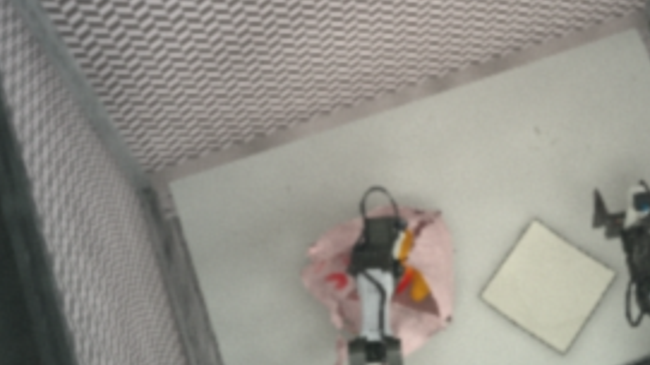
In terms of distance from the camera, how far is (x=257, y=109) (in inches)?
97.78

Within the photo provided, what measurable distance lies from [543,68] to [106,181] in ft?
3.324

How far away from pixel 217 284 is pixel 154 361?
20.24 inches

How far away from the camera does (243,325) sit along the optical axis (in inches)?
97.11

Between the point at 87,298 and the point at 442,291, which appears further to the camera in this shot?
the point at 442,291

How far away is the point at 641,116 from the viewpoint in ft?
8.402

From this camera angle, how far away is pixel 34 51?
185.9cm

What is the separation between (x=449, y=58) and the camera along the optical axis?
2566 millimetres

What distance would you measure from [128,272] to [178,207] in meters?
0.524

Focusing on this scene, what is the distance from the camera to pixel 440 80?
2.631 metres

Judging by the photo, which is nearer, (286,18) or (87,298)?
(87,298)

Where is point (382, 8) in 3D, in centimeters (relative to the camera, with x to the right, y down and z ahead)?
(11.0, -33.2, 225.2)

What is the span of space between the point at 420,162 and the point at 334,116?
0.220 meters

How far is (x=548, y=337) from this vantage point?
239.7cm

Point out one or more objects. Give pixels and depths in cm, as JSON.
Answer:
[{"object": "white square board", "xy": [545, 267], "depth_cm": 245.5}, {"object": "pink bag", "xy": [435, 310], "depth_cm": 244.7}]

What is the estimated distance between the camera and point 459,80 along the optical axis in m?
2.628

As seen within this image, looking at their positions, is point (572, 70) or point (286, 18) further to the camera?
point (572, 70)

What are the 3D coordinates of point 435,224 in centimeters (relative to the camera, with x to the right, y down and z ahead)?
(22.9, 8.7, 244.4)
